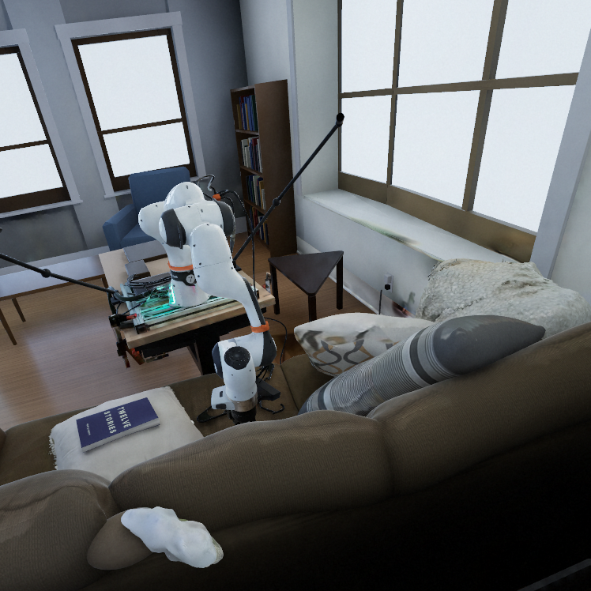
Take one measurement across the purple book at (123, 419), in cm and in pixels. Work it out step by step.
Real size ≈ 22.7 cm
Endpoints: (79, 436), (153, 409)
Apparent size = √((153 - 79)² + (436 - 409)²) = 79 px
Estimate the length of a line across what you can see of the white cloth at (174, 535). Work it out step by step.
Real size ≈ 17.7 cm
Endpoints: (124, 512), (221, 558)
Apparent size = √((221 - 124)² + (558 - 512)²) = 107 px
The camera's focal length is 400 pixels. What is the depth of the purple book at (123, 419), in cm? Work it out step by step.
Distance = focal length × real size / apparent size = 400 × 22.7 / 79 = 114.9 cm
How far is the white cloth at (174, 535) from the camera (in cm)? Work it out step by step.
Distance = focal length × real size / apparent size = 400 × 17.7 / 107 = 66.2 cm
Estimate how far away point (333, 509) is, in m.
0.77
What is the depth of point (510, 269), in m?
1.34
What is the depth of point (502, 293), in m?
1.28
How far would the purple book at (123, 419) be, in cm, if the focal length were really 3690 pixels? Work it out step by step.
Distance = focal length × real size / apparent size = 3690 × 22.7 / 79 = 1060.3 cm
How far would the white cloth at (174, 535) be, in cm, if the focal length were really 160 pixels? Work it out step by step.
Distance = focal length × real size / apparent size = 160 × 17.7 / 107 = 26.5 cm
